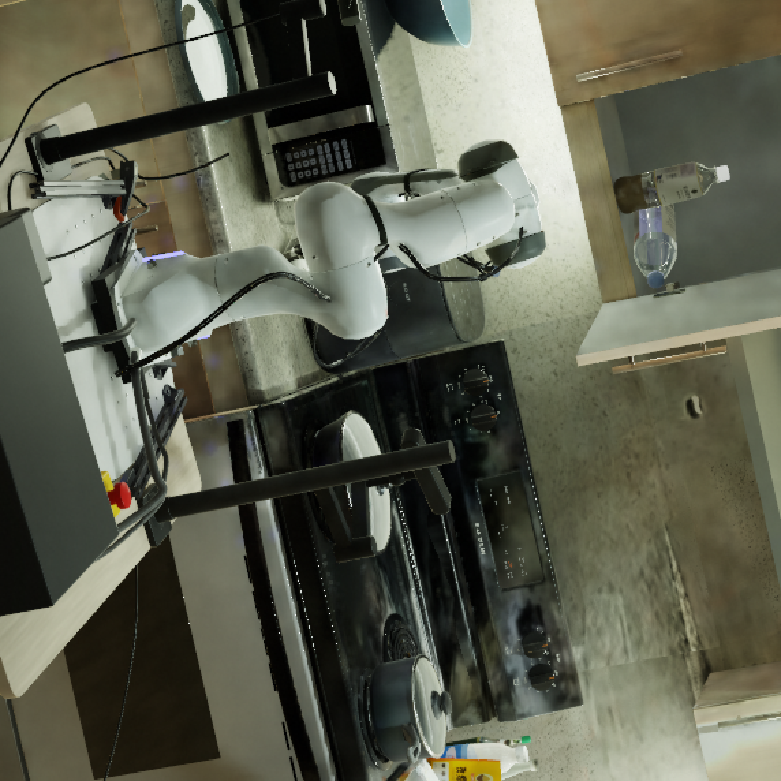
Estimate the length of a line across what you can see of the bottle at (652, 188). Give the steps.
Actual size: about 19.4 cm
Endpoints: (615, 197), (716, 174)
Size in the image = sqrt((716 - 615)^2 + (197 - 174)^2) = 104 px
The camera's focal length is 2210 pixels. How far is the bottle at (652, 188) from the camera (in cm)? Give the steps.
Depth = focal length * actual size / size in the image = 2210 * 19.4 / 104 = 412.2 cm
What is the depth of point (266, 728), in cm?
397.0
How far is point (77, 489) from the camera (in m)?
3.05
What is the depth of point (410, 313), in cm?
426.9
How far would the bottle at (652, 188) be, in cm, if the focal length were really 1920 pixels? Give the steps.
Depth = focal length * actual size / size in the image = 1920 * 19.4 / 104 = 358.2 cm
